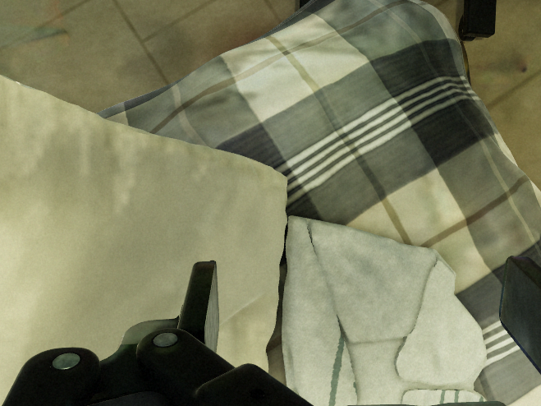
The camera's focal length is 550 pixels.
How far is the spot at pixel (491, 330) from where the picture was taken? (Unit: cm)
67.3 centimetres

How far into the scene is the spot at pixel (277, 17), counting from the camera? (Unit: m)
1.352 metres

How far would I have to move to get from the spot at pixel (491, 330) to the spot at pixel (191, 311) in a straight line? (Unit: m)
0.632 metres

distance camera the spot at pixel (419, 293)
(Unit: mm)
648 millimetres

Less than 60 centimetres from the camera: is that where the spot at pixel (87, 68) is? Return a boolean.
False

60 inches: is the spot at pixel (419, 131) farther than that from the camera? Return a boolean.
False

